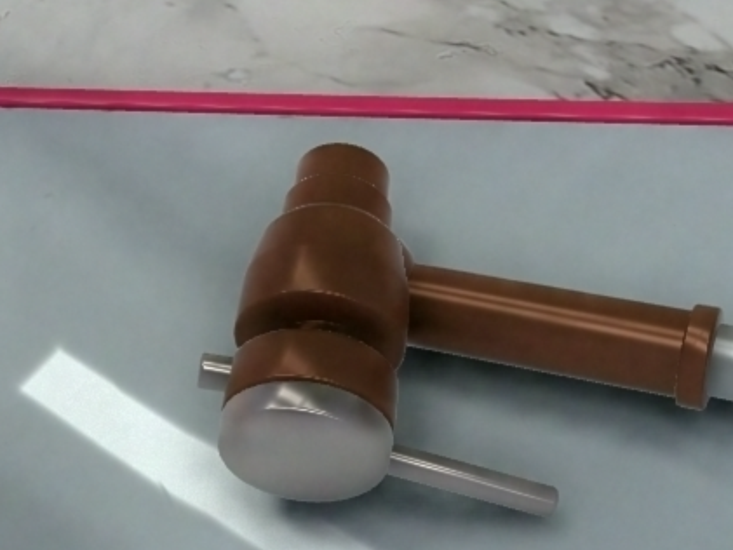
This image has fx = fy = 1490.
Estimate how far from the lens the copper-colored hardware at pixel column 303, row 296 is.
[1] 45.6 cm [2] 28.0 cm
[2] 28.0 cm
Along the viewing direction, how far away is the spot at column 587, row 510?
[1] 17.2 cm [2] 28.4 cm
[2] 28.4 cm
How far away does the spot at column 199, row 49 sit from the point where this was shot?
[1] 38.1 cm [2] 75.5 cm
[1] 38.1 cm
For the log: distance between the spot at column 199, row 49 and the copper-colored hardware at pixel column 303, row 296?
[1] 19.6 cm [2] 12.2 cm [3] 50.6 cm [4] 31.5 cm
[2] 12.2 cm
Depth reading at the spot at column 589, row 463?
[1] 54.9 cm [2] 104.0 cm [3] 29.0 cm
[3] 29.0 cm
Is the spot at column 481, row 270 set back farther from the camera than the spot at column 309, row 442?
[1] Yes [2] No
[1] Yes
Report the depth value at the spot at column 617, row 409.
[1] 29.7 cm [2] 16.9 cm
[1] 29.7 cm
